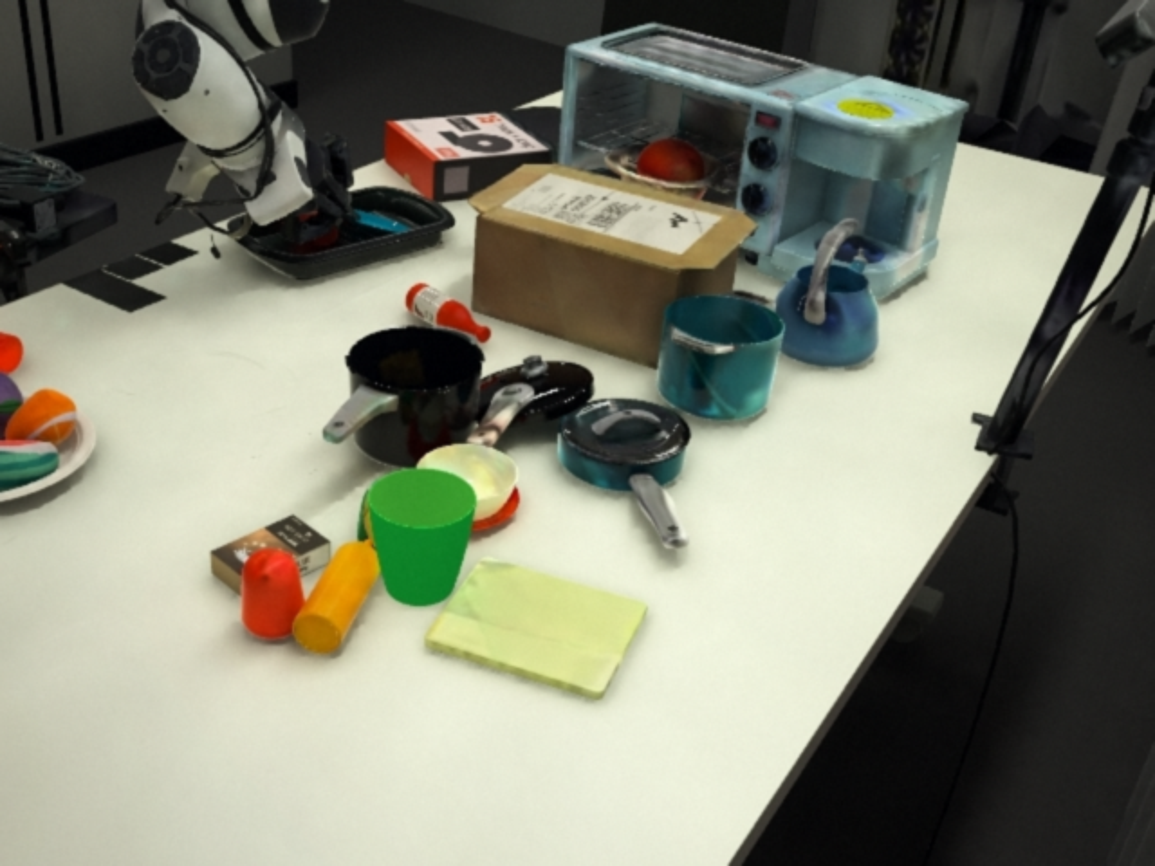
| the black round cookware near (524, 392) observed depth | 117 cm |
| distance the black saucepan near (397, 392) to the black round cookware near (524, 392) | 14 cm |
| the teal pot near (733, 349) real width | 11 cm |
